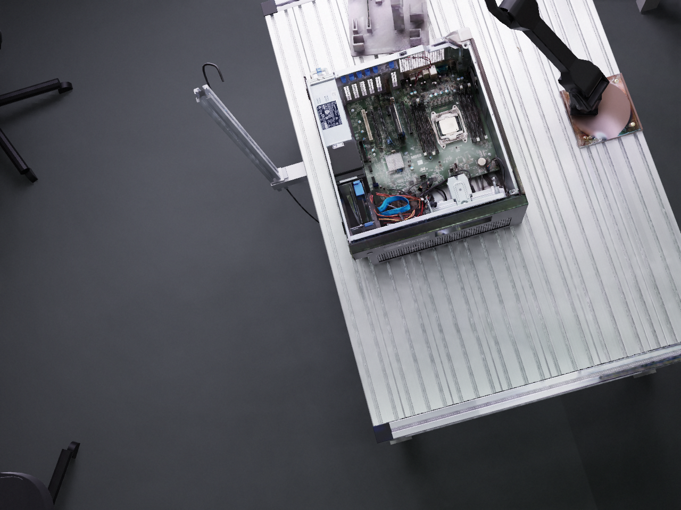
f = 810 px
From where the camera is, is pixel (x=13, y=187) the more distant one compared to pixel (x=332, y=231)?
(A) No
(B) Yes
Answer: (B)
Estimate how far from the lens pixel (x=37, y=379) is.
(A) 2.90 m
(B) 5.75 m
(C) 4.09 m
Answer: (A)
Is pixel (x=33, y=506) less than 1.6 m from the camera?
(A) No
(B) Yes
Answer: (A)
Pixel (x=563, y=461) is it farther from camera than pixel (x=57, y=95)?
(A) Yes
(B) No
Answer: (B)
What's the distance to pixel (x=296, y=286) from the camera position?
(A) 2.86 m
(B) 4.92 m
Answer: (A)
